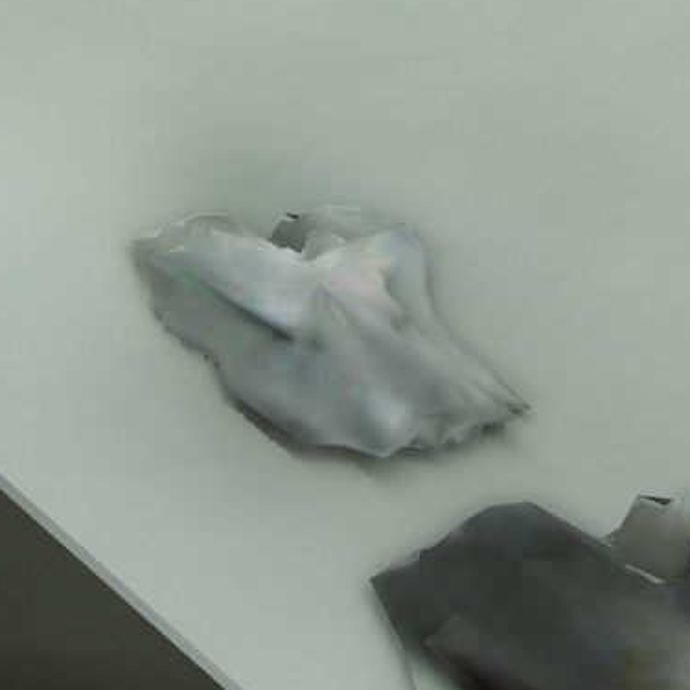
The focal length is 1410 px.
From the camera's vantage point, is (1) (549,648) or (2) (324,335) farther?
(2) (324,335)

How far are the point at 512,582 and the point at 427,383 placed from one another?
0.12 m

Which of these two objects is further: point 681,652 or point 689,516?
point 689,516

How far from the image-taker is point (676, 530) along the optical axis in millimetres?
753

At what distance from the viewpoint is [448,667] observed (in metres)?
0.70

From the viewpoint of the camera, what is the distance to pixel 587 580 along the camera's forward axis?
28.37 inches

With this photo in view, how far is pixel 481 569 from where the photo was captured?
72.5 cm

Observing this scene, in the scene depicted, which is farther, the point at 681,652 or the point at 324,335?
the point at 324,335

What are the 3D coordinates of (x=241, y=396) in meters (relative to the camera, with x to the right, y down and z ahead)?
(-0.056, 0.028, 0.773)

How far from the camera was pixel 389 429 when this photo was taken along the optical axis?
760 mm

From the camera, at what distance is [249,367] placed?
78.1 cm

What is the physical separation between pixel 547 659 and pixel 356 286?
0.23 m

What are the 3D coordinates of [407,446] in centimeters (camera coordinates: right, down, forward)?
(3.4, 5.5, 76.2)

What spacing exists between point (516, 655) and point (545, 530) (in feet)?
0.25

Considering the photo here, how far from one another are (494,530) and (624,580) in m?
0.07

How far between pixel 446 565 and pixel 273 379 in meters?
0.14

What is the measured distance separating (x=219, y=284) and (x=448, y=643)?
0.24 m

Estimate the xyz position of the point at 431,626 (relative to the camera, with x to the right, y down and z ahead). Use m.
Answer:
(0.044, 0.143, 0.709)

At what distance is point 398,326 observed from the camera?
79.8 centimetres

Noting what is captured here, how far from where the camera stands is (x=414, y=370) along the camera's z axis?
770 mm

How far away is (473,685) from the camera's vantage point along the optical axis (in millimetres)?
692
